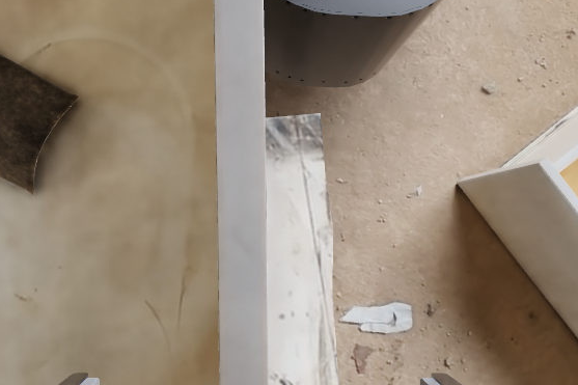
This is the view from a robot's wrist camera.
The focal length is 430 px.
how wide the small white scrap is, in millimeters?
54 mm.

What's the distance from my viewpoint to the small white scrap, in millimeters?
927 mm.

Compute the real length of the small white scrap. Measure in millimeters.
125 mm.

